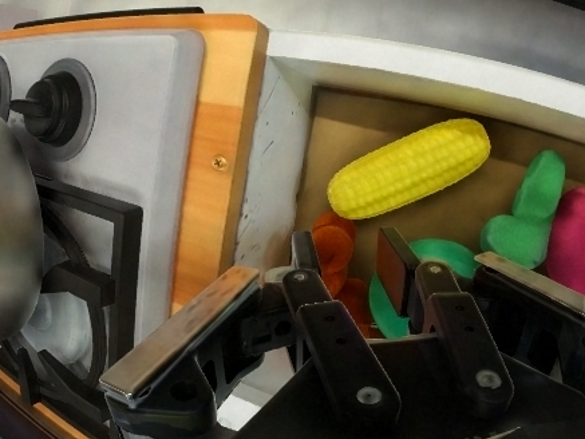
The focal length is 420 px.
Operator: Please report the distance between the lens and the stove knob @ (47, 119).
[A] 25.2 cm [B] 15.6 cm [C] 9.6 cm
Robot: B
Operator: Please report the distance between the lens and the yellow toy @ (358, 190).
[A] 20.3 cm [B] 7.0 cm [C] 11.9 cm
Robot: A
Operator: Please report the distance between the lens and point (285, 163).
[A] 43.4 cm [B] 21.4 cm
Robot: B
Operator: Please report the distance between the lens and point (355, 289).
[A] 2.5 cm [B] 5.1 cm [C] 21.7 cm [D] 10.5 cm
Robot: C
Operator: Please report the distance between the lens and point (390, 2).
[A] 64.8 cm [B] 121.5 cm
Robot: A
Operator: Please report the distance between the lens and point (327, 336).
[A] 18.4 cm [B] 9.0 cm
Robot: B
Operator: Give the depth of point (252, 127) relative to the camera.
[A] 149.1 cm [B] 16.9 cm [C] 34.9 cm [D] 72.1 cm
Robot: B
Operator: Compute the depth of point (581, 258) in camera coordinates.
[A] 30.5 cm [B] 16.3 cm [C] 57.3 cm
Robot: B
